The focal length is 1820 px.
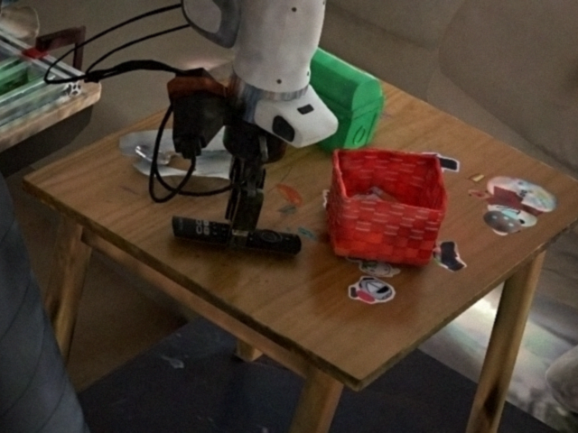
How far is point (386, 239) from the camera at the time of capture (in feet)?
7.11

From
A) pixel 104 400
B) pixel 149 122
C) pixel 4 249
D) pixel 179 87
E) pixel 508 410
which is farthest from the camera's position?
pixel 508 410

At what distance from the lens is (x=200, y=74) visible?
2080mm

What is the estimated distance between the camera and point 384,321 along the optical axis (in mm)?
2092

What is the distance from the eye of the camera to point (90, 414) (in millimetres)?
2681

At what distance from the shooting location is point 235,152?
205.8cm

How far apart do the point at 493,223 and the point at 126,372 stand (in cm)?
72.4

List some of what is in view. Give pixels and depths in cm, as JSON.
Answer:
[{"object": "red open-topped container", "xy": [406, 224], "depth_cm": 215.6}]

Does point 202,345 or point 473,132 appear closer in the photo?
point 473,132

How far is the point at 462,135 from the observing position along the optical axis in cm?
249.6

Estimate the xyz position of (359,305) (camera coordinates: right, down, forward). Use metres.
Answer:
(0.082, 0.103, 2.110)

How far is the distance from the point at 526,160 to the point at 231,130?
0.57m

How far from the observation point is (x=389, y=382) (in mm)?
2890

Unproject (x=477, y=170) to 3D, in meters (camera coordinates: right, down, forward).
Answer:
(0.251, -0.062, 2.426)

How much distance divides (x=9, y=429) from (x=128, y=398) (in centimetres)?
101.0

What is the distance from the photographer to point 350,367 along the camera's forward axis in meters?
2.01

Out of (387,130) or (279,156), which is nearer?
(279,156)

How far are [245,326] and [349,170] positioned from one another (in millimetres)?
259
